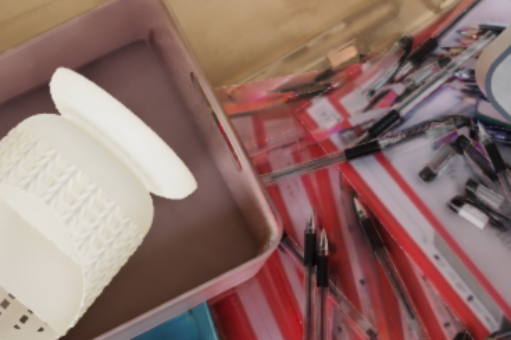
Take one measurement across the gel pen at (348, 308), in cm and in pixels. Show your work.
Physical size ≈ 4.7 cm
Edge pixels: (329, 288), (375, 338)
Apparent size = √((375 - 329)² + (338 - 288)²) = 68 px
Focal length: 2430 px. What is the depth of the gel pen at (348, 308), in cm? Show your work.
Depth = focal length × physical size / apparent size = 2430 × 4.7 / 68 = 168.0 cm
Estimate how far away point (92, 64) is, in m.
1.65
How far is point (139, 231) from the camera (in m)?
1.54
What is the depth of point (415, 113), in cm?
170.3
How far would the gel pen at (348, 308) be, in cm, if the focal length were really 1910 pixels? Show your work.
Depth = focal length × physical size / apparent size = 1910 × 4.7 / 68 = 132.0 cm
